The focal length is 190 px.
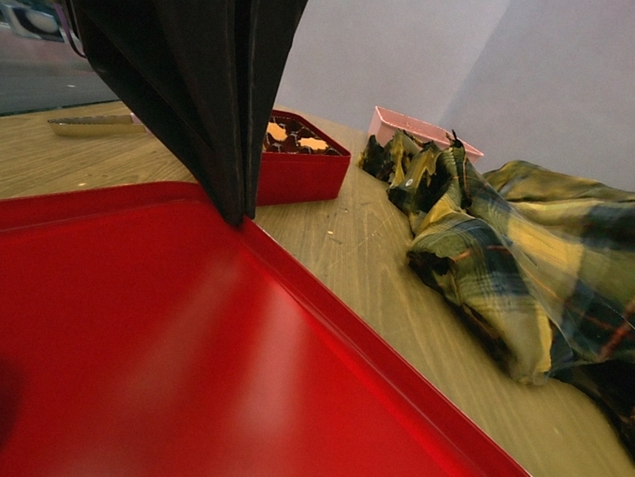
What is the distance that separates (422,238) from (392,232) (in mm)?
70

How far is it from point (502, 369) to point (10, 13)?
1.125 meters

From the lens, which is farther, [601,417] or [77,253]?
[601,417]

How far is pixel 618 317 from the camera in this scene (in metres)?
0.141

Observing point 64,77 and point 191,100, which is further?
point 64,77

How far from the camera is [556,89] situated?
34.8cm

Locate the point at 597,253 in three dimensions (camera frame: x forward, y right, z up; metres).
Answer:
(0.170, 0.247, -0.013)

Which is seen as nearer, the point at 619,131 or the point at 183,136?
the point at 183,136

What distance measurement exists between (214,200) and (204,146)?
0.082ft

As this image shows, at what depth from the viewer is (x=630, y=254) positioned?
0.528ft

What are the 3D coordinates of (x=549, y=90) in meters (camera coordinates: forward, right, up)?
(0.359, 0.432, 0.275)

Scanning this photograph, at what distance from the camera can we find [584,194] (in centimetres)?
19.4

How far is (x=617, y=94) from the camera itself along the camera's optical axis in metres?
0.270

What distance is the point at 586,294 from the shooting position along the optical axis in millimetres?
152

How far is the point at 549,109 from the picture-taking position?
352mm

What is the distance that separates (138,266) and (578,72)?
2.069ft

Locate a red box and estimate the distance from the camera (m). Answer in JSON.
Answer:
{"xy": [283, 172], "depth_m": 0.210}

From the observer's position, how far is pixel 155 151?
10.08 inches
